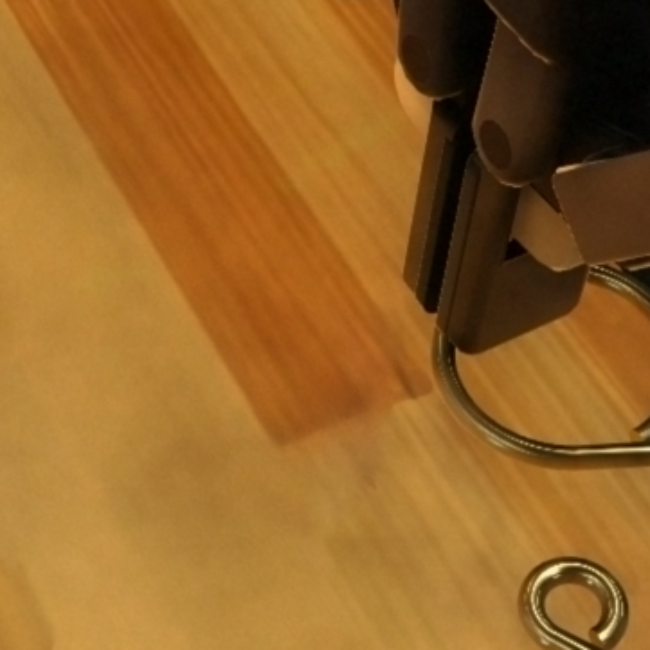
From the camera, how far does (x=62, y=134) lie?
1.050 feet

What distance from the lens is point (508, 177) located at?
20.3 centimetres

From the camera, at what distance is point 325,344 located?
29.7 cm

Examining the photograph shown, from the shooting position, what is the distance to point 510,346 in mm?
301

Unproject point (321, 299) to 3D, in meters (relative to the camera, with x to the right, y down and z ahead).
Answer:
(-0.001, -0.005, 0.303)

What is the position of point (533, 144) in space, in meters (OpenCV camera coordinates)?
(0.025, -0.021, 0.196)

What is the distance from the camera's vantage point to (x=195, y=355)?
0.293 meters

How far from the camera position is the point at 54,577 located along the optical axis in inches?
10.48

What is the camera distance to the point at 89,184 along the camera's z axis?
31.3cm

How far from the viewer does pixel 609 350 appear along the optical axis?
30.2 centimetres

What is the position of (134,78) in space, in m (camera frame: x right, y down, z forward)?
(-0.038, -0.050, 0.331)

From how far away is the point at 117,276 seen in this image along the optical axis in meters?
0.302

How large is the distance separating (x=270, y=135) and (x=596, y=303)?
71 millimetres
